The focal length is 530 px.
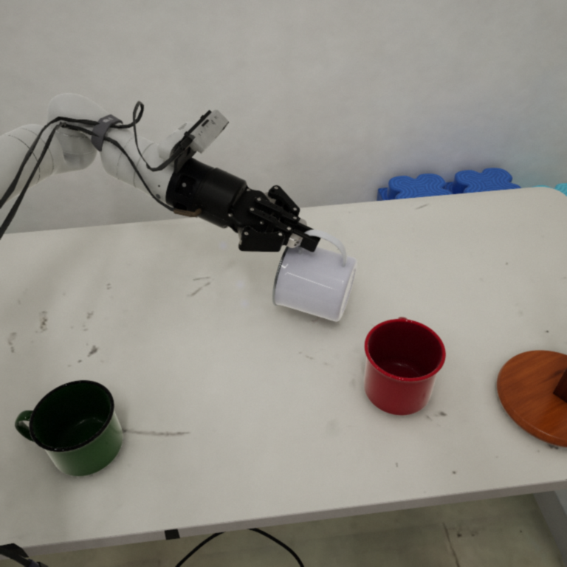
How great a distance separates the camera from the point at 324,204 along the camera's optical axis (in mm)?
1256

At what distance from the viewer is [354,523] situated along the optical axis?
115.9 cm

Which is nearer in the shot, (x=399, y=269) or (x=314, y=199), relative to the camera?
(x=399, y=269)

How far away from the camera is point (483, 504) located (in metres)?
1.181

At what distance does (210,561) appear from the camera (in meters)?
1.111

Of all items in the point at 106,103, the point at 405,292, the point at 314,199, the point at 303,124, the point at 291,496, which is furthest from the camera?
the point at 314,199

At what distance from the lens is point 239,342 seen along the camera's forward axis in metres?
0.800

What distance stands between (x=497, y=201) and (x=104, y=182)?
0.818 m

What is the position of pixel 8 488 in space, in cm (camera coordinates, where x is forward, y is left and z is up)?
(64.3, 33.2, -24.7)

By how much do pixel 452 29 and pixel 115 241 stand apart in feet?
2.466

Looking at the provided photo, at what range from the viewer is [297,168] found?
46.55 inches

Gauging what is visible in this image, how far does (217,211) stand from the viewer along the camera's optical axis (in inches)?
28.42

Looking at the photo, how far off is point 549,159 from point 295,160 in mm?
598

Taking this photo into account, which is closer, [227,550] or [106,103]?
[106,103]

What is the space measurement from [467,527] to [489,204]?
2.258ft

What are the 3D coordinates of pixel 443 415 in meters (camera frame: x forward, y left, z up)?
(0.699, -0.210, -0.173)

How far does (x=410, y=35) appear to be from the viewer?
39.84 inches
